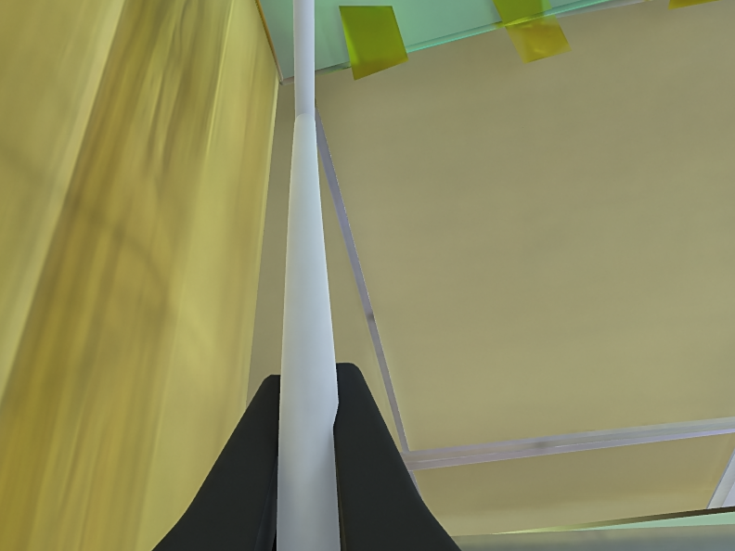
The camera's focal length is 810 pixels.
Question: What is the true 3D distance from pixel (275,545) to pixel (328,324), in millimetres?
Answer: Just about 29 millimetres.

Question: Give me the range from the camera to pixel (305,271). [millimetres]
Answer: Roughly 122 millimetres.

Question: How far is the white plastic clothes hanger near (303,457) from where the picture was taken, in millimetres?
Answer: 87 millimetres from the camera.

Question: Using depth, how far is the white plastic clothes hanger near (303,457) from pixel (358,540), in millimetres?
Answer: Close to 17 millimetres.

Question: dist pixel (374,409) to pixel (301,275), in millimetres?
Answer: It comes to 32 millimetres.

